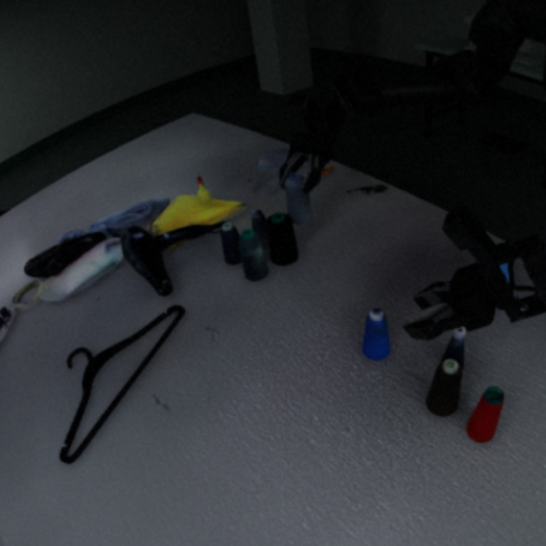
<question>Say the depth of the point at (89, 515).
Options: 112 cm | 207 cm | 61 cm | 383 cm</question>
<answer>61 cm</answer>
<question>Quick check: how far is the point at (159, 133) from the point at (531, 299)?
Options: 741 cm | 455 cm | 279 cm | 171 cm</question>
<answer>171 cm</answer>
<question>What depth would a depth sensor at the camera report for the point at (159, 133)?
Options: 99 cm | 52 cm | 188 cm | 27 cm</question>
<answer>188 cm</answer>
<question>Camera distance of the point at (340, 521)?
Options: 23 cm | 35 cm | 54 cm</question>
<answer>54 cm</answer>
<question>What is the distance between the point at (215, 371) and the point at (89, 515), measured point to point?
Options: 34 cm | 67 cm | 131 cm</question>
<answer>34 cm</answer>
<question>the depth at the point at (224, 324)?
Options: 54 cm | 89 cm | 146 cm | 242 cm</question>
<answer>89 cm</answer>
